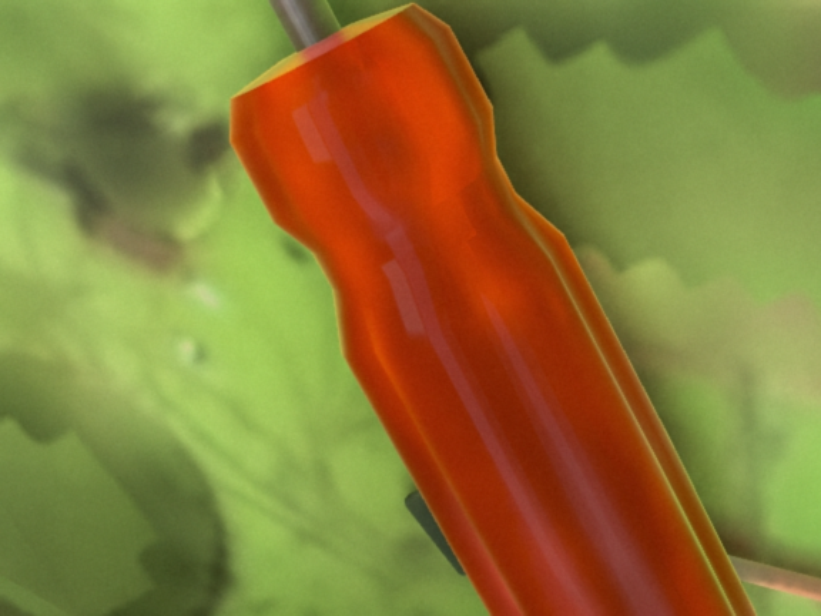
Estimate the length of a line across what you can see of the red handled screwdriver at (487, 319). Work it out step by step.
True size ≈ 3.1 cm
Edge pixels: (360, 387), (582, 270)
Size in pixels = √((582 - 360)² + (387 - 270)²) = 251 px
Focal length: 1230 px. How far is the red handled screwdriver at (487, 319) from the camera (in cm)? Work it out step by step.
Distance = focal length · true size / size in pixels = 1230 · 3.1 / 251 = 15.2 cm
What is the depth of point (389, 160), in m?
0.135
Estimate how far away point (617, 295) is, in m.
0.170
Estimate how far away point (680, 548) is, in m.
0.154
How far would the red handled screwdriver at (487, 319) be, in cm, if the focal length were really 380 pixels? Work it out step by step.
Distance = focal length · true size / size in pixels = 380 · 3.1 / 251 = 4.7 cm
